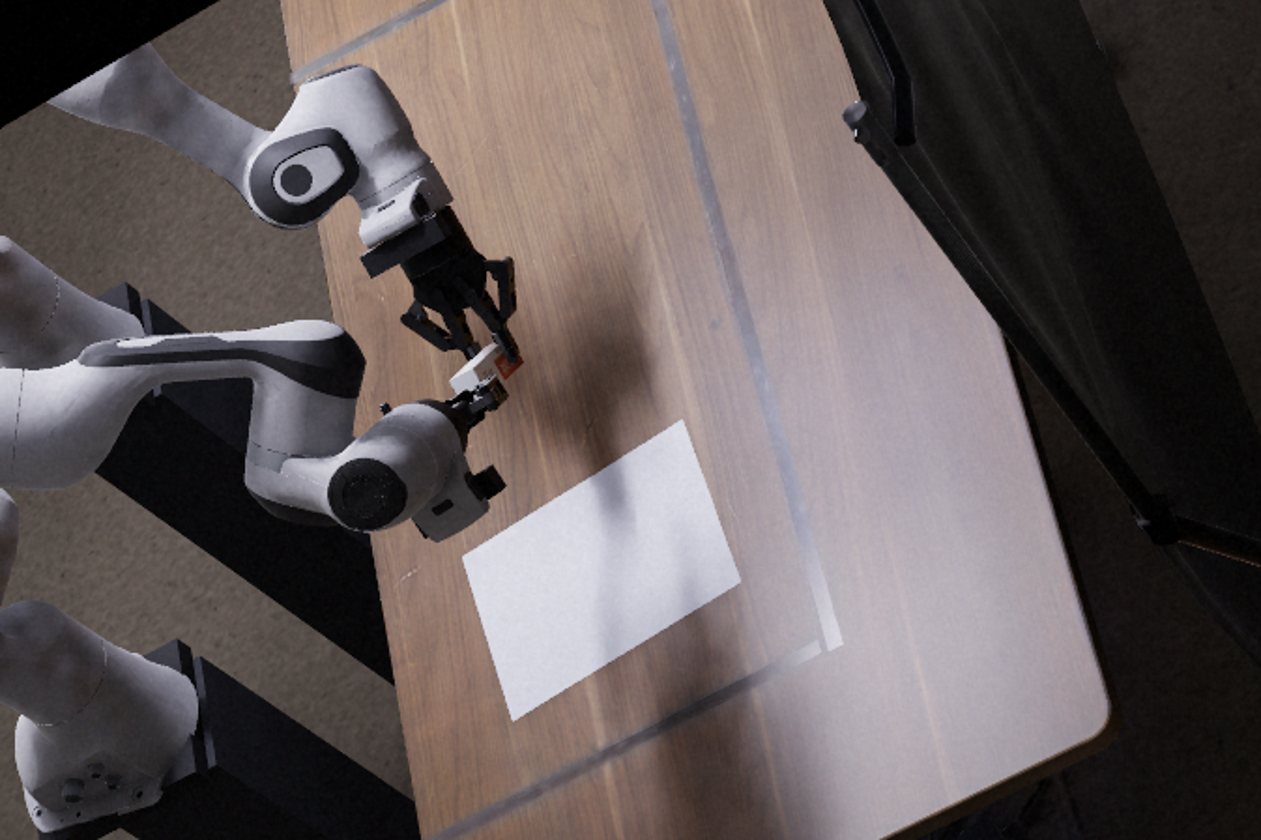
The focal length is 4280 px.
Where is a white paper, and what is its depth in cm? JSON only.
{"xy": [543, 579], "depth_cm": 436.2}
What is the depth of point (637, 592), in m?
4.291
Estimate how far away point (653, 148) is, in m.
4.584
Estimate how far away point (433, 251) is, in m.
4.322
